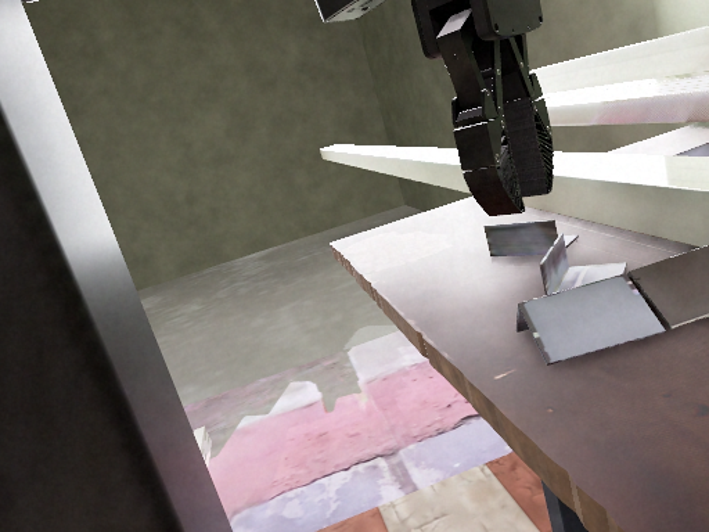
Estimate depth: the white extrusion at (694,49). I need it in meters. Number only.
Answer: 0.898
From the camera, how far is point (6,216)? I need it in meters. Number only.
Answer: 0.304
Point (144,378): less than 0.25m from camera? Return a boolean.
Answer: false
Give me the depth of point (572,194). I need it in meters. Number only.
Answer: 0.467
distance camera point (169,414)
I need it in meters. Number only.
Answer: 0.434
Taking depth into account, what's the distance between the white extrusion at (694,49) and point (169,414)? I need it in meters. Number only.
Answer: 0.953
